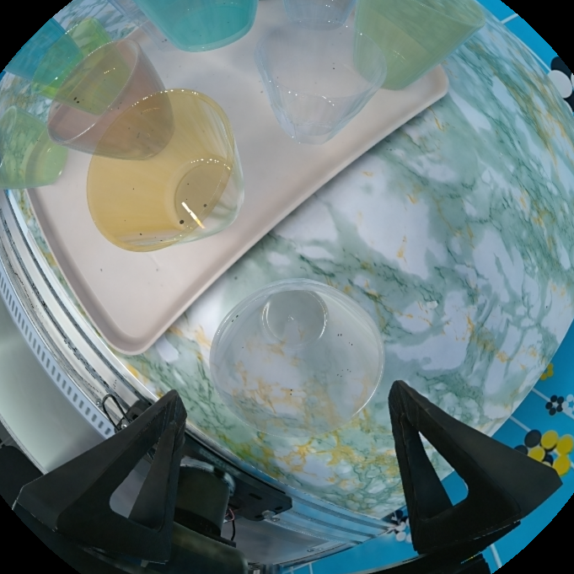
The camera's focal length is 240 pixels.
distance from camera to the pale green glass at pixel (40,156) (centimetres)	10.8
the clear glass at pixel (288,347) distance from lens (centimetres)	17.2
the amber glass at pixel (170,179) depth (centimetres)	14.4
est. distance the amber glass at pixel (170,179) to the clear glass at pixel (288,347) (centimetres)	14.5
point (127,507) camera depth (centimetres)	23.0
